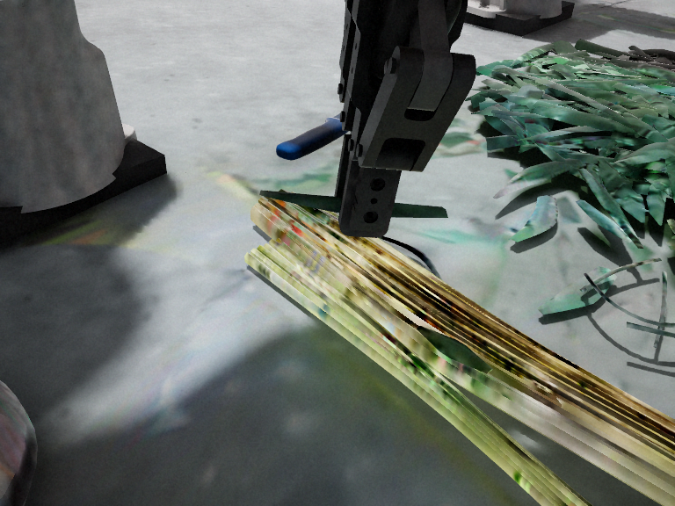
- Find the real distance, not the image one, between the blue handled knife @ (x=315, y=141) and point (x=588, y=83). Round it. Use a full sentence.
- As the crow flies, the blue handled knife @ (x=315, y=141) to point (x=588, y=83) is 12 in.
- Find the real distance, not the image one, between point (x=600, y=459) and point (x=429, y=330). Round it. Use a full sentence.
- As the crow flies, point (x=600, y=459) to point (x=429, y=330) is 4 in.
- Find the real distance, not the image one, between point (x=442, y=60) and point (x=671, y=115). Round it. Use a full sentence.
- As the crow flies, point (x=442, y=60) to point (x=671, y=115) is 20 in.
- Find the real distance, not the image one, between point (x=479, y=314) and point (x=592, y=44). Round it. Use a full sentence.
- As the crow flies, point (x=479, y=314) to point (x=592, y=44) is 23 in.
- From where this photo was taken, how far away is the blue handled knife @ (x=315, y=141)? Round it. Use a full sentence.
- From the viewpoint of this photo, the blue handled knife @ (x=315, y=141) is 22 in away.
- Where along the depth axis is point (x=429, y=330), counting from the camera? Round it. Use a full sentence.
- Looking through the camera, point (x=429, y=330) is about 13 in away.
